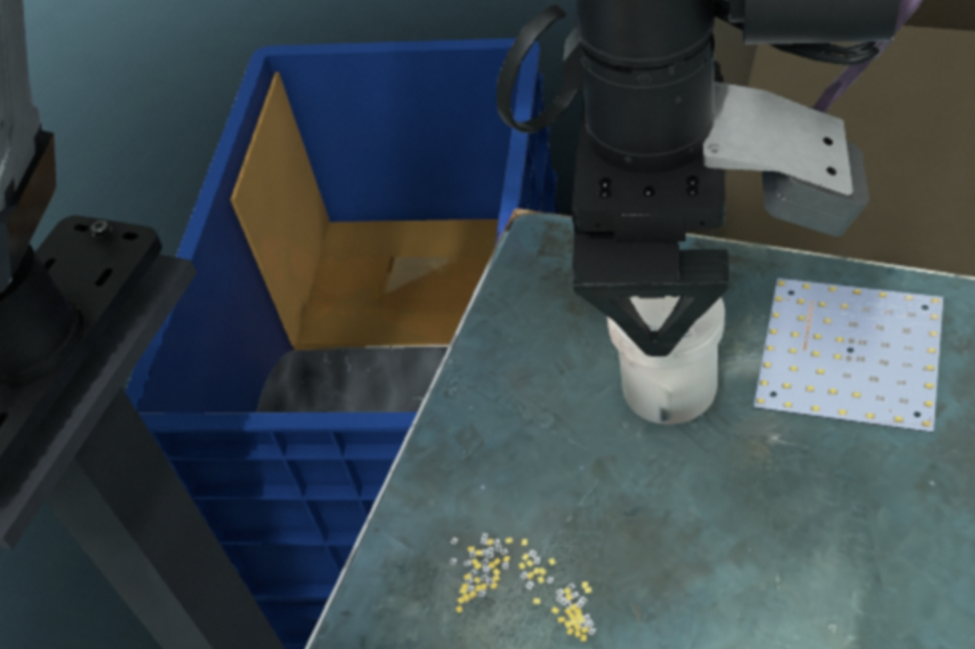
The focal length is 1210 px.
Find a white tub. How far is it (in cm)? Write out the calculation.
Position in the image: (659, 405)
Opposite edges: (623, 389), (717, 383)
Size in pixels = sqrt((717 - 623)^2 + (389 - 383)^2) = 94 px
Actual size: about 5.3 cm
Distance = focal length * actual size / size in pixels = 1210 * 5.3 / 94 = 68.2 cm
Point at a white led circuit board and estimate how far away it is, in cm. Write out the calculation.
Position in the image: (793, 362)
Opposite edges: (765, 341), (938, 365)
Size in pixels = sqrt((938 - 765)^2 + (365 - 341)^2) = 175 px
Actual size: about 9.9 cm
Distance = focal length * actual size / size in pixels = 1210 * 9.9 / 175 = 68.5 cm
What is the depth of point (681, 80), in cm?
49.4
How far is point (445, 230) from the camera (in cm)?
139.8
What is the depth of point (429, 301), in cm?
132.9
